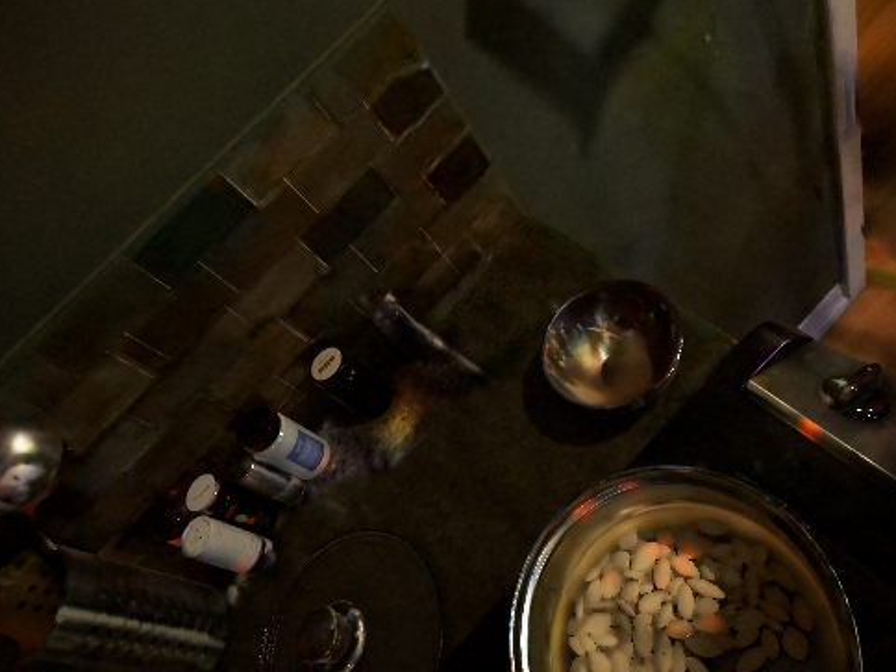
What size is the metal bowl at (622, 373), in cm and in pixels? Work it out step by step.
Real span ≈ 12.1 cm
Edges: (541, 346), (681, 346)
Apparent span = 681 - 541 = 140 px
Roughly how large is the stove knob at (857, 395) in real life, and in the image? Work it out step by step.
Real span ≈ 4.6 cm
Edges: (827, 404), (882, 389)
Apparent span = √((882 - 827)² + (404 - 389)²) = 57 px
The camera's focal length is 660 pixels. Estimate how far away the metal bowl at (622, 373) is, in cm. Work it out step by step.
Depth = focal length · real span / apparent span = 660 · 12.1 / 140 = 57.0 cm
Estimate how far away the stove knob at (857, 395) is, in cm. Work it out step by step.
Depth = focal length · real span / apparent span = 660 · 4.6 / 57 = 53.3 cm
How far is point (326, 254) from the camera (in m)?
0.64
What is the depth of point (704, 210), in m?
1.01
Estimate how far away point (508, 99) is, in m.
0.69
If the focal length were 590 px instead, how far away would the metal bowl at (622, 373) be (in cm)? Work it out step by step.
Depth = focal length · real span / apparent span = 590 · 12.1 / 140 = 51.0 cm
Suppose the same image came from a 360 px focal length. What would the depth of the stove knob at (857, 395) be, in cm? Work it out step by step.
Depth = focal length · real span / apparent span = 360 · 4.6 / 57 = 29.1 cm
